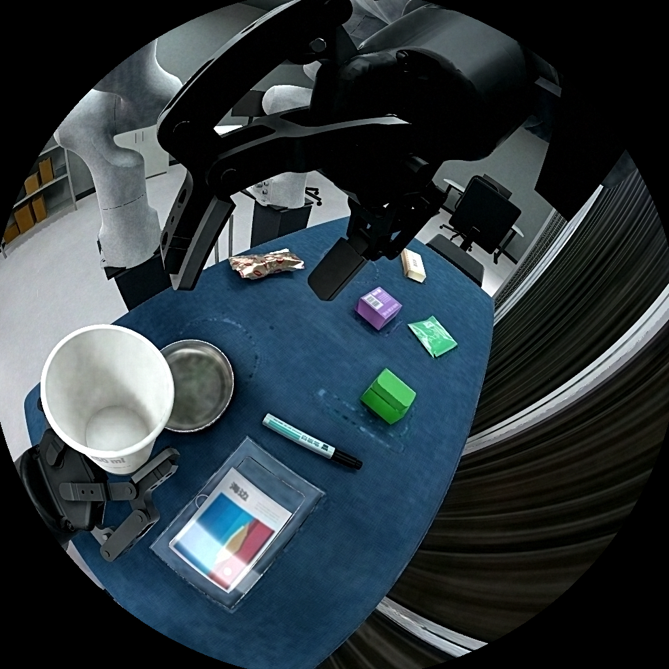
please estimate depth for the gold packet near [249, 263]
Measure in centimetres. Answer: It's about 41.0 centimeters away.
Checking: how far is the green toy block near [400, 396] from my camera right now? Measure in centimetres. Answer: Its depth is about 30.9 centimeters.
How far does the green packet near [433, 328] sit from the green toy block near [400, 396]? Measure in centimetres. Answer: That's roughly 24.6 centimeters.
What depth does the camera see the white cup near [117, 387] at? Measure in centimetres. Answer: The white cup near [117, 387] sits about 11.3 centimeters away.
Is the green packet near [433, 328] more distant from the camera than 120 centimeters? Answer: No.
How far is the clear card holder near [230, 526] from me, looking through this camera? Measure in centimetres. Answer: That's 19.4 centimeters.
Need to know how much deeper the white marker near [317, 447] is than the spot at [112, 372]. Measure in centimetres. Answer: 17.1 centimeters farther.
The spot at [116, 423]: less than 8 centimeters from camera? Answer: No.
